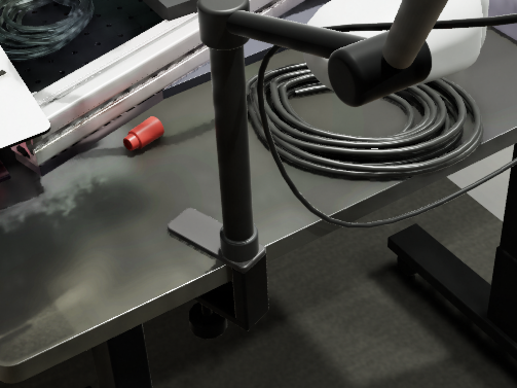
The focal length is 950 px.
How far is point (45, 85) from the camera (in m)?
0.89
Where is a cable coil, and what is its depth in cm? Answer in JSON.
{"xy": [29, 0], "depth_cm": 102.1}
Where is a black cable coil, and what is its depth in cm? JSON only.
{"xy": [401, 161], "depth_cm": 75.6}
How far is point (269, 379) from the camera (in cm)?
169.8
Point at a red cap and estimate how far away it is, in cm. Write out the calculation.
Pixel: (152, 126)
Opposite edges: (125, 146), (161, 122)
Size in pixels = √((161 − 125)² + (146 − 122)²) = 43 px
Physical size ≈ 3.7 cm
Distance = focal length × physical size ÷ size in pixels = 950 × 3.7 ÷ 43 = 81.7 cm
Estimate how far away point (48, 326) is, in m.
0.66
